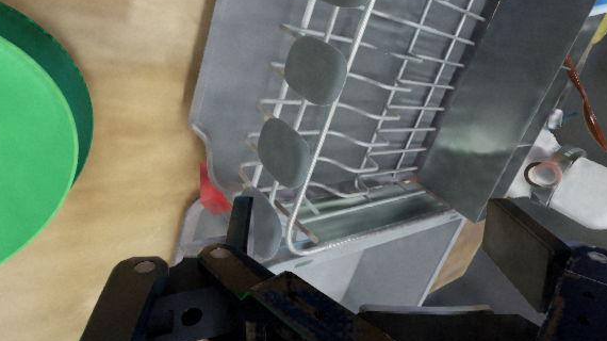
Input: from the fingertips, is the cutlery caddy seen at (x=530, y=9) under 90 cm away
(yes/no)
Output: Yes.
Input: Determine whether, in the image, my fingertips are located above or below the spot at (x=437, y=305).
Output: Above.
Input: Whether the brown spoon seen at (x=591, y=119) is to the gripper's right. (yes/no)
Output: Yes.
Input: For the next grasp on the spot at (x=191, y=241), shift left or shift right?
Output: Left.
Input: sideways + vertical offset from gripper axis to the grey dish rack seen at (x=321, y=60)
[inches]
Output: 0.3 in to the left and 1.9 in up.
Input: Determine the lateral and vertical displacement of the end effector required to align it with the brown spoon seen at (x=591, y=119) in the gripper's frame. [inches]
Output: 12.3 in to the right and 1.4 in down.
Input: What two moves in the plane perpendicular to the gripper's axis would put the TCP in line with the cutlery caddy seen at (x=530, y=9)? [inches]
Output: 9.7 in to the right and 3.3 in up.
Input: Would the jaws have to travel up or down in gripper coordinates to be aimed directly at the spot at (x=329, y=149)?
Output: Down.
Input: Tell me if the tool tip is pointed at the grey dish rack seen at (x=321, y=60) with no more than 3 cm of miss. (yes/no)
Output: No.
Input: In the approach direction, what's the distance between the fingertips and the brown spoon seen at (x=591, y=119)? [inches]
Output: ~11.4 in.
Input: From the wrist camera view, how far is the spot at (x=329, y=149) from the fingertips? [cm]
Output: ~29.3 cm.
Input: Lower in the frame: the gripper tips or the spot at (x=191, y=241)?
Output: The spot at (x=191, y=241).
